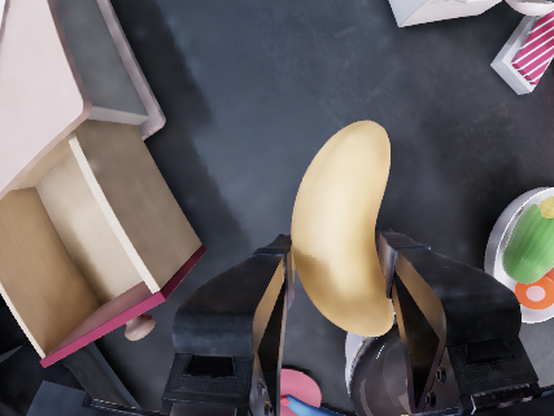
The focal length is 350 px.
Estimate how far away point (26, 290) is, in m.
0.165
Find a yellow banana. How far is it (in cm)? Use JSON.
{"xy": [340, 169], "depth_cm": 12.8}
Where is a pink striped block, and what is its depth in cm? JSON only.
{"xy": [531, 65], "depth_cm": 22.4}
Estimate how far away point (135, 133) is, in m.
0.217
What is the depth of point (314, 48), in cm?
23.8
